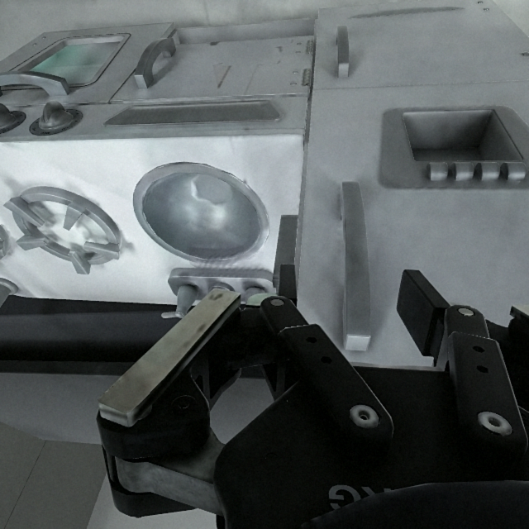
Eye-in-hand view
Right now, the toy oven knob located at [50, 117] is 0.398m from the gripper tips.
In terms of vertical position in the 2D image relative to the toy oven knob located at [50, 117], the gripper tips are further down.
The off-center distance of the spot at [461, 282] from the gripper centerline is 0.075m right.
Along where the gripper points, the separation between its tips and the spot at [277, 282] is 0.094m.
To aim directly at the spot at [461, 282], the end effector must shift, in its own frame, down.
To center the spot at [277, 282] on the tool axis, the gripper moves 0.036m left and 0.044m down.
